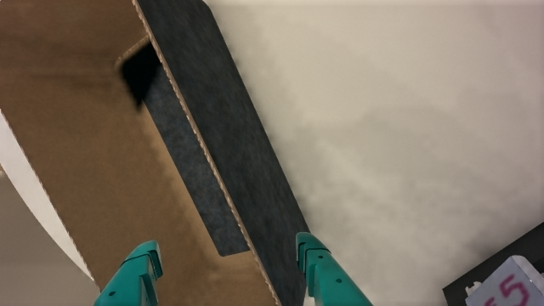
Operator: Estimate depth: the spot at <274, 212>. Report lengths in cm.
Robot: About 16.6 cm from the camera.
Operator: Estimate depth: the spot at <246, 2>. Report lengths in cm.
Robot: About 19.2 cm from the camera.
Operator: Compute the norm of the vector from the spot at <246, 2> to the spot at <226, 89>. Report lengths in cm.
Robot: That's roughly 7.5 cm.
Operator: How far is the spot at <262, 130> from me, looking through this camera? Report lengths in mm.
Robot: Its depth is about 202 mm.
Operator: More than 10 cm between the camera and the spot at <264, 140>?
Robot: yes
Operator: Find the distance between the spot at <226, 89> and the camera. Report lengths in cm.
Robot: The spot at <226, 89> sits about 16.9 cm away.
